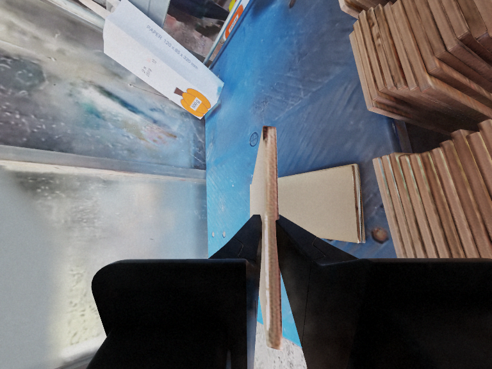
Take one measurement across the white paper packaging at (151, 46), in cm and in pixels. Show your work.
True span ~ 15.7 cm
Endpoints: (131, 71), (164, 31)
Span in pixels = sqrt((164 - 131)**2 + (71 - 31)**2) = 52 px
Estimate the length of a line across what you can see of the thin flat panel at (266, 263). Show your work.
True span ~ 10.9 cm
Endpoints: (262, 128), (269, 347)
Span in pixels = sqrt((269 - 262)**2 + (347 - 128)**2) = 219 px
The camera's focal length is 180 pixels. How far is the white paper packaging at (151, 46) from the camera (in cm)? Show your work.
Distance from the camera = focal length * true span / span in pixels = 180 * 15.7 / 52 = 54.3 cm
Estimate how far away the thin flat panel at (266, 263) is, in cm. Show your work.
Distance from the camera = focal length * true span / span in pixels = 180 * 10.9 / 219 = 9.0 cm
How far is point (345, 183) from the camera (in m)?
0.268
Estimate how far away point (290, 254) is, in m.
0.073
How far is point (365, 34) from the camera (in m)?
0.218
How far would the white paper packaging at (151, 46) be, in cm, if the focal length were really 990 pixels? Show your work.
Distance from the camera = focal length * true span / span in pixels = 990 * 15.7 / 52 = 298.9 cm
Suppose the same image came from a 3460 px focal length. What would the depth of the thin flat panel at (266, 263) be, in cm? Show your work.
Distance from the camera = focal length * true span / span in pixels = 3460 * 10.9 / 219 = 172.2 cm
